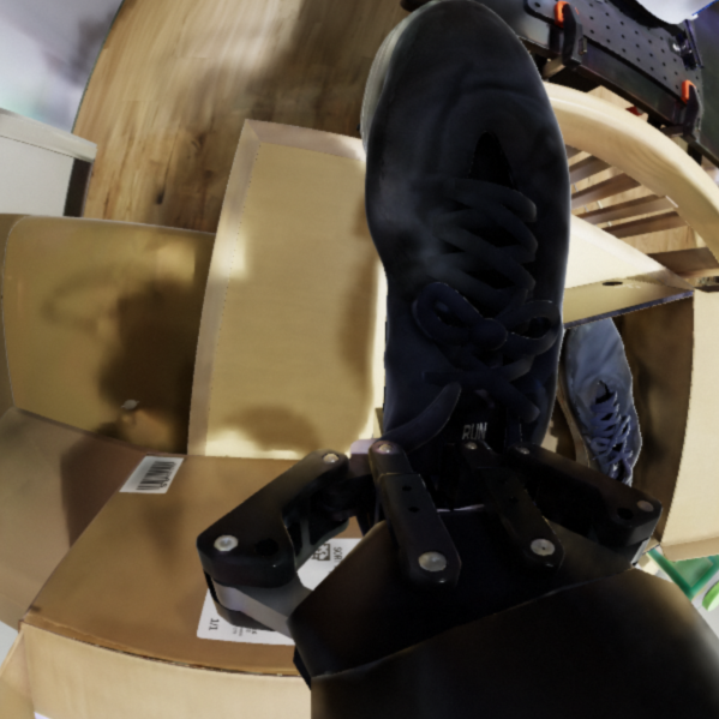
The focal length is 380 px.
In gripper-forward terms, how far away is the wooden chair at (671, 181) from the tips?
Around 14.2 centimeters.
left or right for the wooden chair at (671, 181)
Right.
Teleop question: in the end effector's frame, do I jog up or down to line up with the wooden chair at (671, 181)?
Up.
